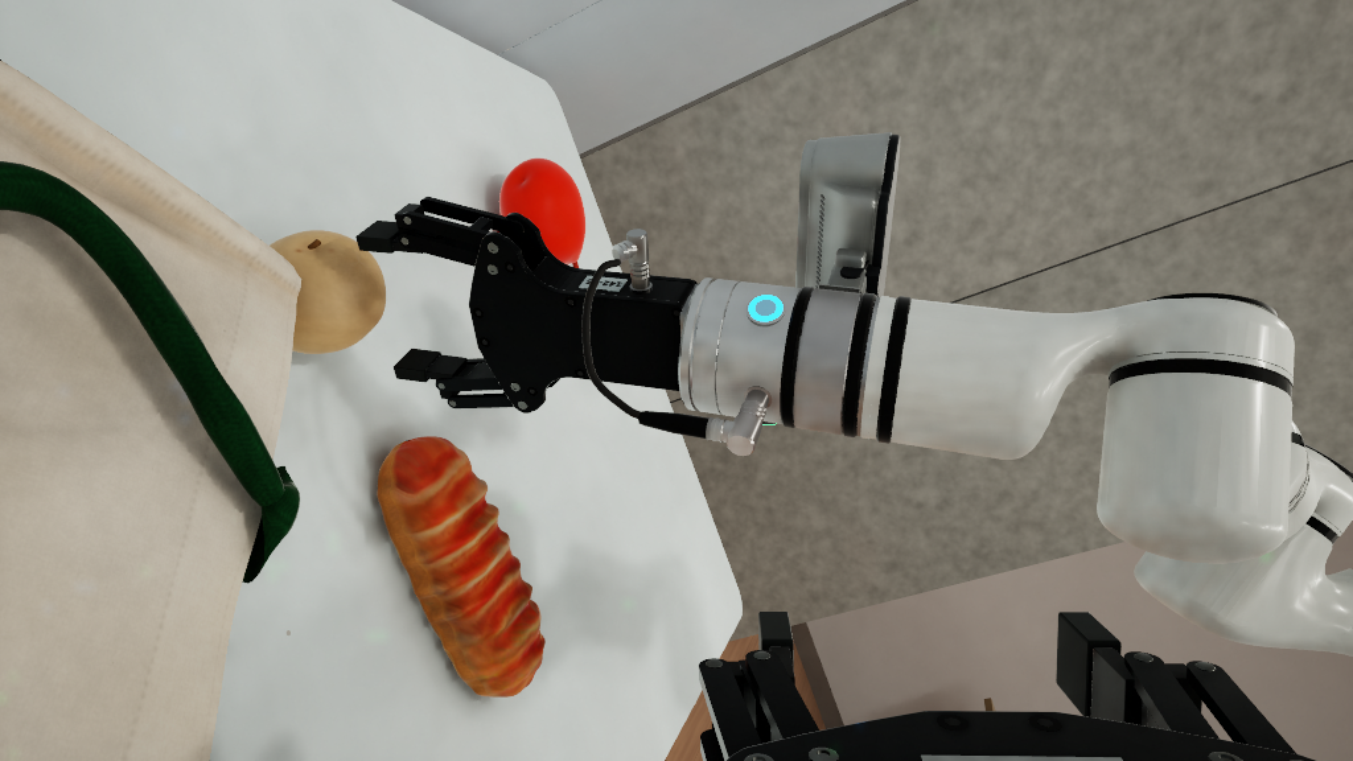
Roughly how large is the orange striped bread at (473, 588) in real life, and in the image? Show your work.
Actual size ≈ 14.4 cm
Edge pixels: (407, 440), (519, 692)
Apparent size = √((519 - 407)² + (692 - 440)²) = 276 px
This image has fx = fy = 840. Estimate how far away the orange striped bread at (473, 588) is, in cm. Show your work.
Distance from the camera = focal length × actual size / apparent size = 840 × 14.4 / 276 = 43.8 cm
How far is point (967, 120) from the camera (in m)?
1.055
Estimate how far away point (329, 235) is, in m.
0.395
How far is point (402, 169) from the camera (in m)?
0.558
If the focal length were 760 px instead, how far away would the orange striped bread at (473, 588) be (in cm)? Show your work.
Distance from the camera = focal length × actual size / apparent size = 760 × 14.4 / 276 = 39.7 cm
